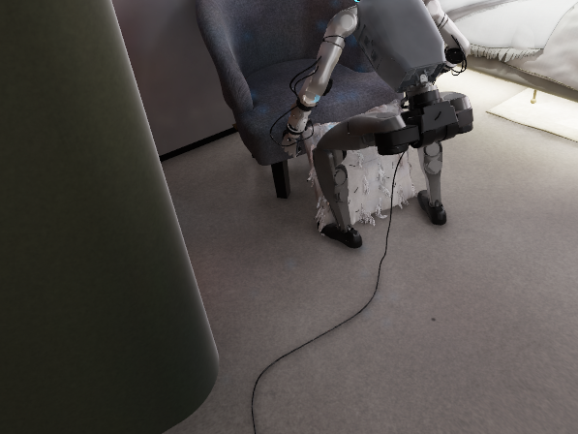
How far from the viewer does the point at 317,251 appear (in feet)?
6.197

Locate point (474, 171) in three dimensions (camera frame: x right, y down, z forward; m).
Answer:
(0.785, -0.192, 2.176)

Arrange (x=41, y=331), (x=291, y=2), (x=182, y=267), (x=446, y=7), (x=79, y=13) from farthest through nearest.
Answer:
(x=446, y=7) > (x=291, y=2) > (x=182, y=267) > (x=41, y=331) > (x=79, y=13)

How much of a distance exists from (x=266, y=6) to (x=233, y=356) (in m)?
1.530

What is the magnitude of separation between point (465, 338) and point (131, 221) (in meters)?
1.027

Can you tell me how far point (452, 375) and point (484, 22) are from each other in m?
1.906

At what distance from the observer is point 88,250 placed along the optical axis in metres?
0.997

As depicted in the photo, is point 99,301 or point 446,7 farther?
point 446,7

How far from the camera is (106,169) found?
94.6 centimetres

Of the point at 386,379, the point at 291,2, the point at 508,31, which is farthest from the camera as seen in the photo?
the point at 508,31

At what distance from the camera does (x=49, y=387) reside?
110.3 centimetres

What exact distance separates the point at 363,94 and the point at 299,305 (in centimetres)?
84.5

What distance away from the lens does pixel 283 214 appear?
82.32 inches

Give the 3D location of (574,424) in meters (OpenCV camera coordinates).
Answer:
(0.693, 0.503, 1.288)

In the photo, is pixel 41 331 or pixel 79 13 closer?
pixel 79 13

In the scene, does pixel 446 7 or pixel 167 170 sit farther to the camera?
pixel 446 7

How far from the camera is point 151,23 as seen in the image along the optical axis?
2.209 meters

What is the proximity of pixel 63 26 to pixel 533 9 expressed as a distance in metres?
2.348

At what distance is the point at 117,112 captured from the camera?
934mm

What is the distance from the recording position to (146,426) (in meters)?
1.333

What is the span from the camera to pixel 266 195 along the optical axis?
2216mm

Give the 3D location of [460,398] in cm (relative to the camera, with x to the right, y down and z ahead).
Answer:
(44.7, 47.4, 137.2)

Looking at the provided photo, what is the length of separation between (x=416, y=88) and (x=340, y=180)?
0.431 m
